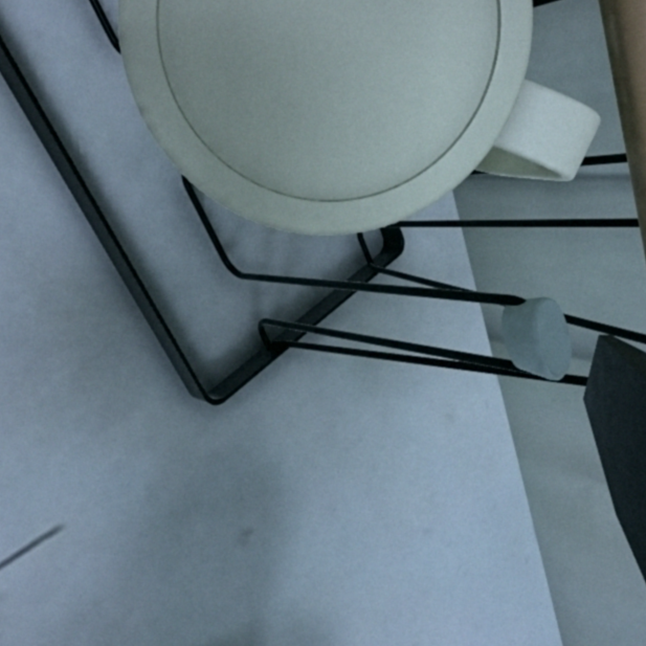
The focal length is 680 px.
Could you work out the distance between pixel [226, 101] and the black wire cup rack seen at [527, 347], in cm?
9.7 cm
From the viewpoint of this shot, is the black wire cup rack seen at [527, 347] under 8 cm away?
No
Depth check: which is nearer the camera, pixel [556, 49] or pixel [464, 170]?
Pixel [464, 170]
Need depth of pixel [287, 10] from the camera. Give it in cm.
13.1 cm
